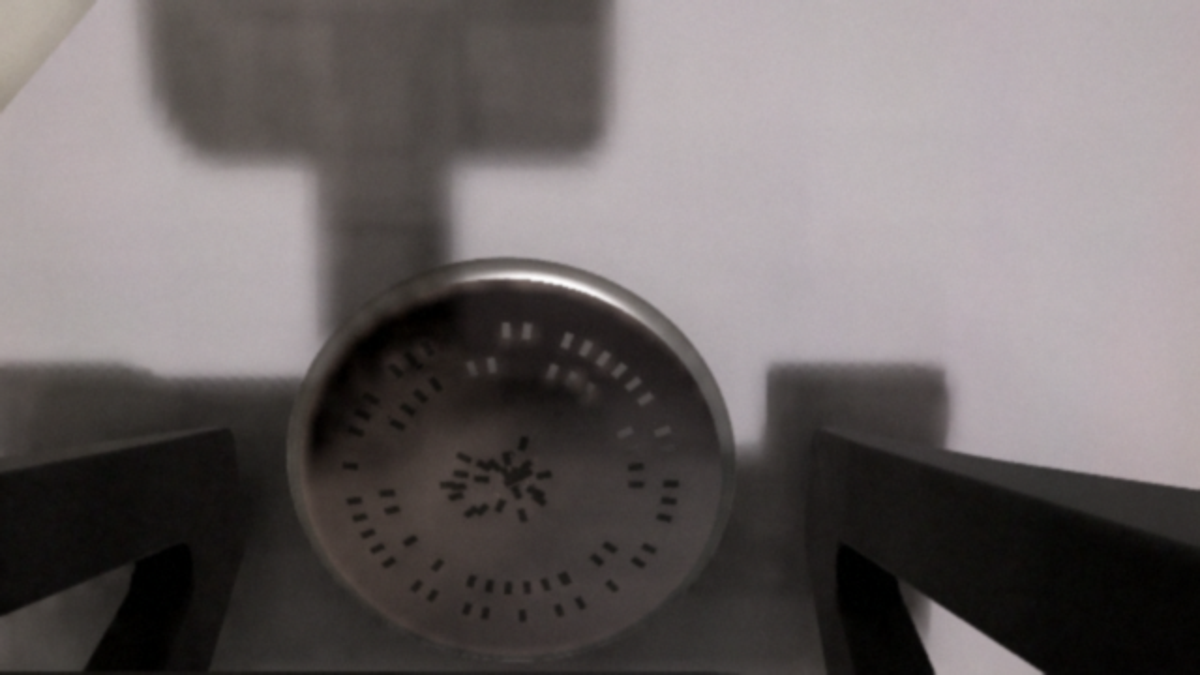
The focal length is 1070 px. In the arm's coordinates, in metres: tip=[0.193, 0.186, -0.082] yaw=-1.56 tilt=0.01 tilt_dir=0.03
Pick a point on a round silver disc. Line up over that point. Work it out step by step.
Round silver disc: pixel (490, 420)
Where the gripper would land: (528, 455)
Gap right in the image ≈ -0.004 m
Gap up in the image ≈ 0.004 m
Image right, in the arm's axes = (cos(yaw), sin(yaw)) = (cos(-1.56), sin(-1.56)) = (0.011, -1.000)
Image up, in the arm's axes = (-sin(yaw), cos(yaw)) = (1.000, 0.011)
Move = gap right × image right + gap up × image up = -0.004 × (0.011, -1.000) + 0.004 × (1.000, 0.011) = (0.004, 0.004) m
New position = tip + move = (0.193, 0.186) + (0.004, 0.004) = (0.197, 0.190) m
Distance to move = √(0.004² + 0.004²) = 0.006 m
Lined up to begin with (within 0.02 m)? 0.006 < 0.02, so yes
